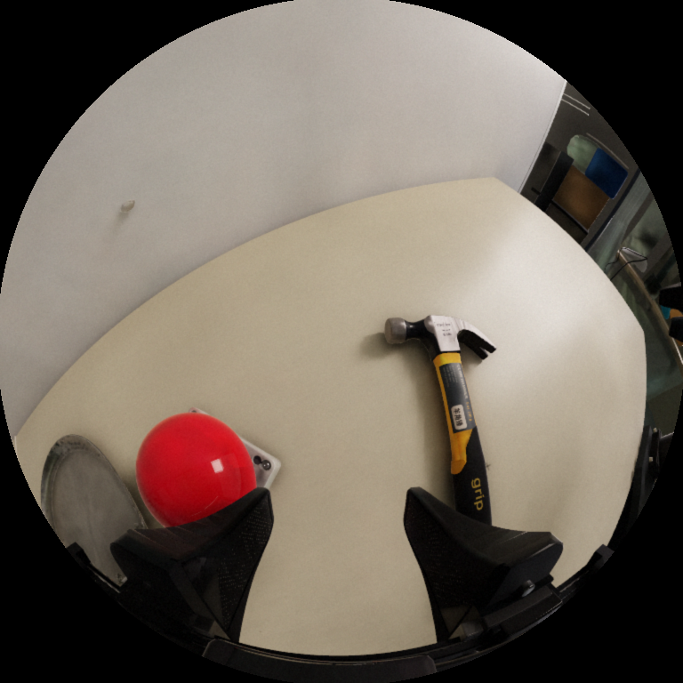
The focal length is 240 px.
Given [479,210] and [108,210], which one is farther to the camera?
[479,210]

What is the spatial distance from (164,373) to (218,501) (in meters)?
0.16

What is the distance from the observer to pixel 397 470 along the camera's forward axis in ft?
0.55

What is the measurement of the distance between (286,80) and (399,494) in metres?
0.40

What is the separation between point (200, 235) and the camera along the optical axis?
0.23m

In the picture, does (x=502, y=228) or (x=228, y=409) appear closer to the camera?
(x=228, y=409)

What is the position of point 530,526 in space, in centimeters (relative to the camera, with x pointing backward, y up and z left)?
(-13.1, -18.5, -18.9)

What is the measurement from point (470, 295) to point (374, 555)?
0.943 feet

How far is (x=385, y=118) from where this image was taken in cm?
23.0

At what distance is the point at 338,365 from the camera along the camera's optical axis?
0.21 m

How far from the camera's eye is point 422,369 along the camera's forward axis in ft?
0.69

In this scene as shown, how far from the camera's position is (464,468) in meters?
0.15

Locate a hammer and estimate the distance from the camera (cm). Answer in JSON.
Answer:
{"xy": [469, 453], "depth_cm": 15.2}

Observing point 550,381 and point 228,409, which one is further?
point 550,381

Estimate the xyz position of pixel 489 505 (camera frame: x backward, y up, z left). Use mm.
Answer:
(-131, -130, -117)

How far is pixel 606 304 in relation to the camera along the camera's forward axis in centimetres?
29.6

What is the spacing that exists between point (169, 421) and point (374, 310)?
203 millimetres

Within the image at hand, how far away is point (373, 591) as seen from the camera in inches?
4.46
